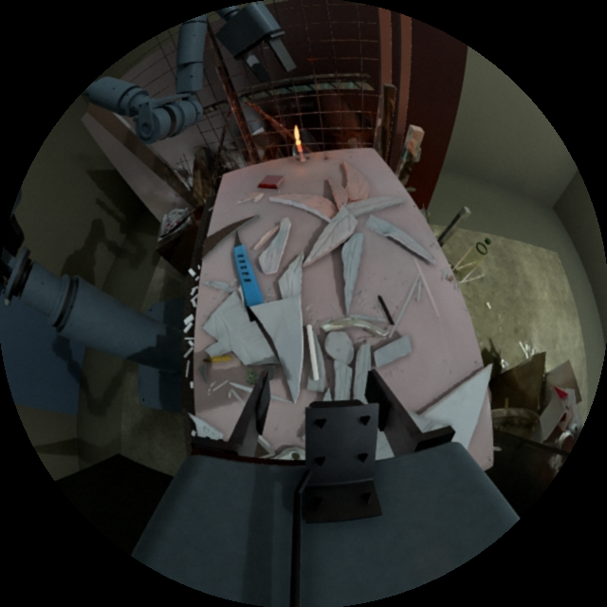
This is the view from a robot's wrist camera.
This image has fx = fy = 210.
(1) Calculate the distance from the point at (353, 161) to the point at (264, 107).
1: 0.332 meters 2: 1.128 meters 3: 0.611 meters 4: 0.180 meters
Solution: 3
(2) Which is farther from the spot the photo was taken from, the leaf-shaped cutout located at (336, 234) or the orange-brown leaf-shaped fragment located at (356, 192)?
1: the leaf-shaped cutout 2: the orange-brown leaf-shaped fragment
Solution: 2
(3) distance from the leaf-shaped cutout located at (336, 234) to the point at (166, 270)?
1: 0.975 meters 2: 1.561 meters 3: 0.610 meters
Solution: 2
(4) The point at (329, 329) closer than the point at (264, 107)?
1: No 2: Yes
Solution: 2
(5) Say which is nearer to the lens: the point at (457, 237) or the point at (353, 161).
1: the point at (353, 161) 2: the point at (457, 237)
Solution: 1
